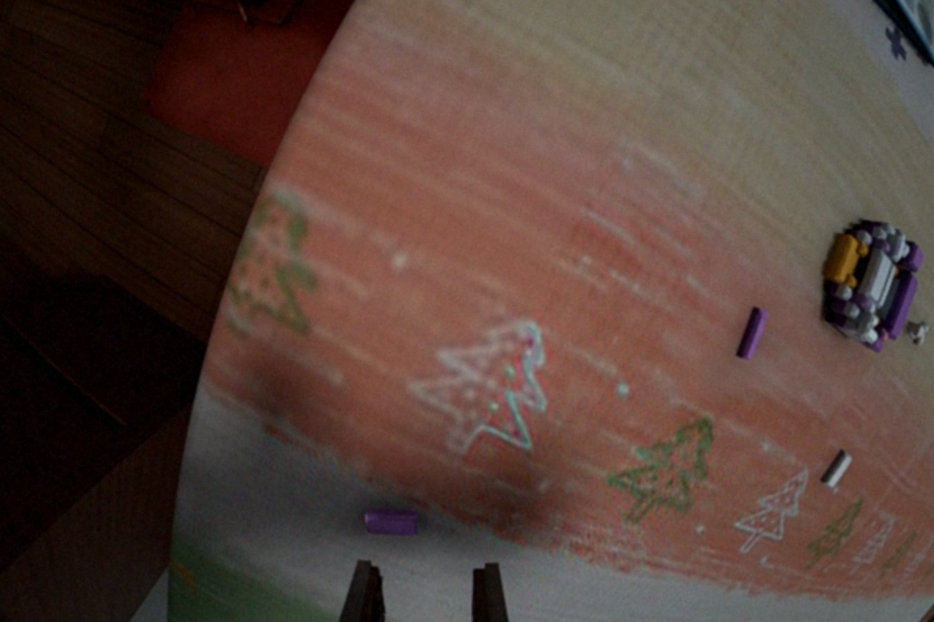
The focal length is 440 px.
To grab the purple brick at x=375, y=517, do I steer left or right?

left

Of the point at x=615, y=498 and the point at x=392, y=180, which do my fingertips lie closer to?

point at x=615, y=498

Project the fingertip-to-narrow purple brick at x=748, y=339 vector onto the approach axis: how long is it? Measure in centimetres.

2.6

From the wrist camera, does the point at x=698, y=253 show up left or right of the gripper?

right

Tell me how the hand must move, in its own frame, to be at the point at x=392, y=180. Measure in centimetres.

0.9 left, 10.4 up, 2.9 forward

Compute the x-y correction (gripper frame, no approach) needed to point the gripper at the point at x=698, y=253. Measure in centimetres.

7.5 right, 8.6 up

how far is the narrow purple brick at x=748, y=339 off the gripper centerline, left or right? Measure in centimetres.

9.6 right

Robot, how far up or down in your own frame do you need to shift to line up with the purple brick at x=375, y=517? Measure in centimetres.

0.4 up

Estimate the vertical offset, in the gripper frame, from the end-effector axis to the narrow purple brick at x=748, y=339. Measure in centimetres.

6.1 up

